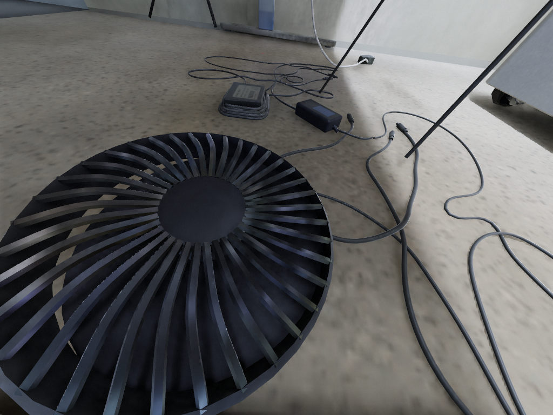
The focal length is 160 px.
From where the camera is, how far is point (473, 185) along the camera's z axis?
0.299 metres

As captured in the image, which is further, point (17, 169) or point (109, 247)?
point (17, 169)

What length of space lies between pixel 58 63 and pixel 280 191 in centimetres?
80.2

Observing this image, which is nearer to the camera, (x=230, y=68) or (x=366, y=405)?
(x=366, y=405)

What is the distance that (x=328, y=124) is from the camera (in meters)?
0.346

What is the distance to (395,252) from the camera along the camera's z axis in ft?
0.676

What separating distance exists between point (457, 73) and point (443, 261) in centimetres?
120.6

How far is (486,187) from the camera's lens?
299 millimetres

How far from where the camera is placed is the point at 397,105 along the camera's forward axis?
0.502m

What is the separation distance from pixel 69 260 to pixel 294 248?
0.388 feet

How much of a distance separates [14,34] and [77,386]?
1.220 metres

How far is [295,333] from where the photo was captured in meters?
0.089

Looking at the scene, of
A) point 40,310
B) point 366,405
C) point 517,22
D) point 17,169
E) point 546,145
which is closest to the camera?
point 40,310

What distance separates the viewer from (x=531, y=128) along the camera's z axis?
485 millimetres

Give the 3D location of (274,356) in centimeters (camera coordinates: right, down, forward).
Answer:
(-0.1, 7.6, 8.2)

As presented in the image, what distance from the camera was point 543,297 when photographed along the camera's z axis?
7.41 inches

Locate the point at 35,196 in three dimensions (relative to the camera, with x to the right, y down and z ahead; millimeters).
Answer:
(-148, -6, 99)
